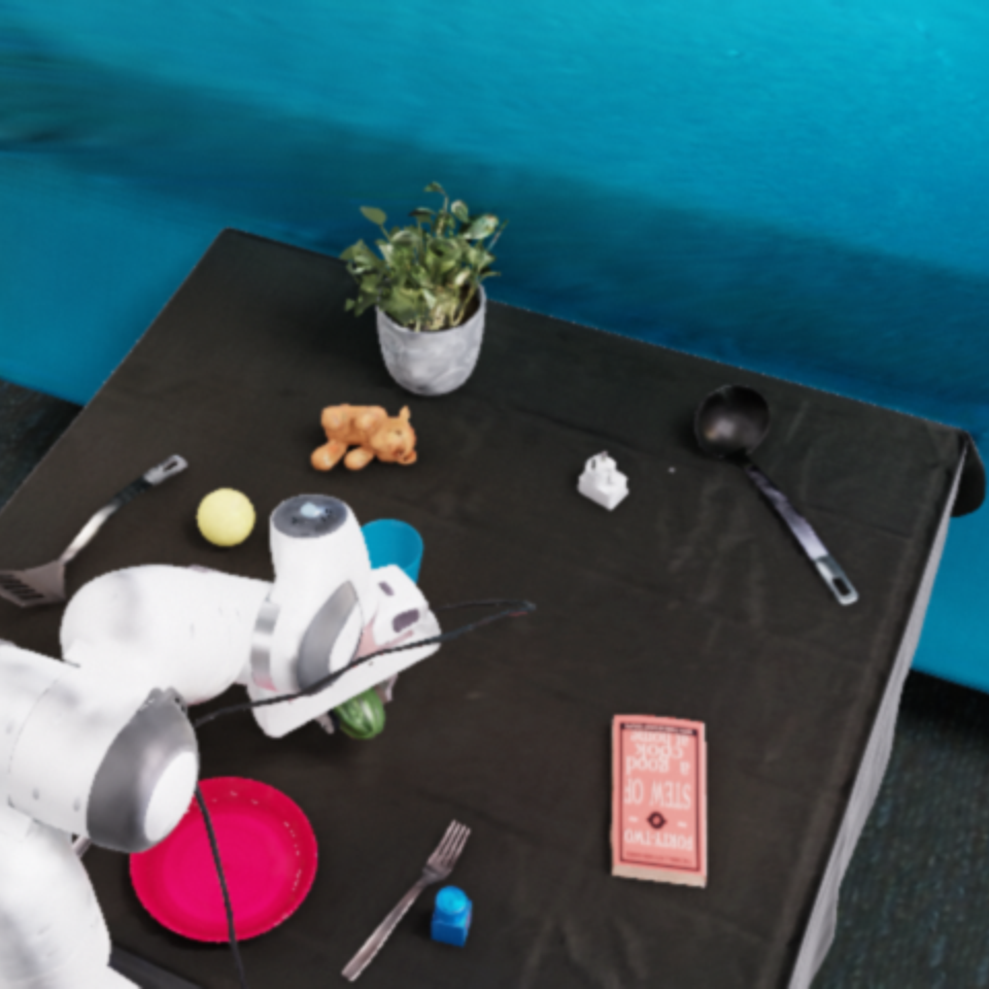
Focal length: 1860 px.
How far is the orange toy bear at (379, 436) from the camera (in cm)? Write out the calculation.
Physical span ≈ 10.2 cm
Edge pixels: (328, 436), (414, 436)
Span in pixels = 414 - 328 = 86 px
Distance = focal length * physical span / span in pixels = 1860 * 10.2 / 86 = 220.6 cm
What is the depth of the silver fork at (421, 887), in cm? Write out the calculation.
Physical span ≈ 19.0 cm
Edge pixels: (353, 980), (465, 827)
Span in pixels = sqrt((465 - 353)^2 + (980 - 827)^2) = 190 px
Distance = focal length * physical span / span in pixels = 1860 * 19.0 / 190 = 186.0 cm
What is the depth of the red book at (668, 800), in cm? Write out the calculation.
Physical span ≈ 8.9 cm
Edge pixels: (612, 800), (704, 800)
Span in pixels = 704 - 612 = 92 px
Distance = focal length * physical span / span in pixels = 1860 * 8.9 / 92 = 179.9 cm
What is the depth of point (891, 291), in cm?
204.8
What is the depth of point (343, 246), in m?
2.465
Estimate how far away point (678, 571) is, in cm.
206.4
